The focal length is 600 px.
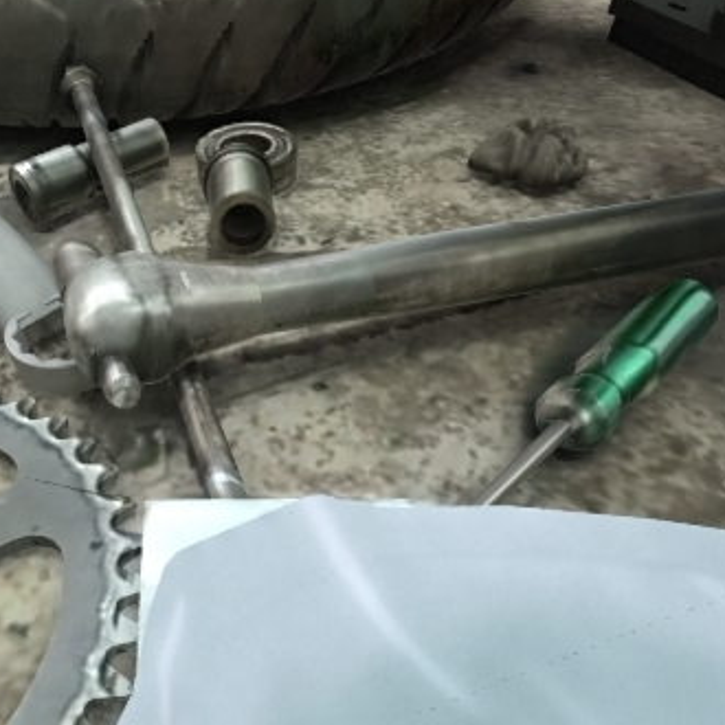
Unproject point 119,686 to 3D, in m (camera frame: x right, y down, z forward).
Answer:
(-0.062, 0.083, 0.127)

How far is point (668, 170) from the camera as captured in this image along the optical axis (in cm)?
37.3

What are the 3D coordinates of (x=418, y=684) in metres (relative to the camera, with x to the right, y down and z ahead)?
(0.011, 0.067, 0.113)

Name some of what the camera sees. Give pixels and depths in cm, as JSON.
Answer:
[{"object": "silver spacer collar", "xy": [240, 212], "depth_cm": 30.5}, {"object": "silver ring spanner", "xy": [25, 280], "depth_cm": 22.8}, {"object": "green handled screwdriver", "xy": [596, 392], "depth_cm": 20.6}]

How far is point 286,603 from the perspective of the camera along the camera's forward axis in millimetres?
132

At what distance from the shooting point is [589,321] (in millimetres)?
272

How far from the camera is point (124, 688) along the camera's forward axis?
0.127 m

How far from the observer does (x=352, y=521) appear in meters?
0.151

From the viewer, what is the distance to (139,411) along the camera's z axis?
212 mm

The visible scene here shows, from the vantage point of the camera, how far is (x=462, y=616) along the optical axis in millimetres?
127

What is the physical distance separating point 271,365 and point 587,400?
10.9cm

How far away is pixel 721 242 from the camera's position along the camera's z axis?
0.270 m
